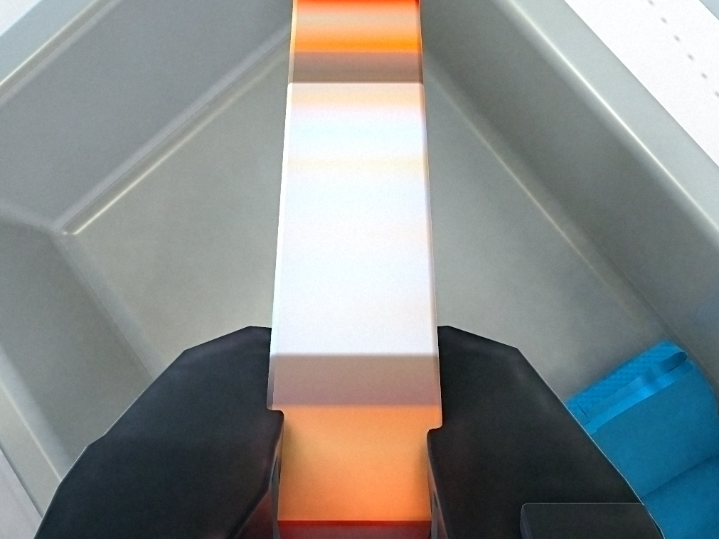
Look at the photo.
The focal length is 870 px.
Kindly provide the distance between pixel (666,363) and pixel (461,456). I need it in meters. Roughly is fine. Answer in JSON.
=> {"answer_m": 0.17}
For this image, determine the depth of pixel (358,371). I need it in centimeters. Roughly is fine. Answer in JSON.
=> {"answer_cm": 9}
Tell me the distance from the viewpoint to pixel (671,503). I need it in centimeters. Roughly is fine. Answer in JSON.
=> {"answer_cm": 25}
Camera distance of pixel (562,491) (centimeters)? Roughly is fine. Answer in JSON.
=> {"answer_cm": 7}
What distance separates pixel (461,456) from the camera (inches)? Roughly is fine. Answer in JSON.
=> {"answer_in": 3}
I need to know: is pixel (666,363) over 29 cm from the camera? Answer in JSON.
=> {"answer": false}
